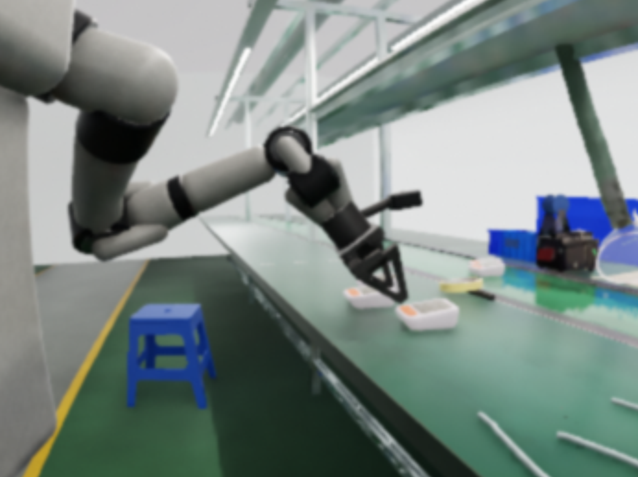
3D distance between the black machine located at x=579, y=247 and the stool located at x=170, y=319: 5.2 ft
additional distance the blue bin located at x=524, y=238 beyond the black machine located at x=579, y=247: 0.8 ft
depth of the stool located at x=170, y=319: 6.1 ft
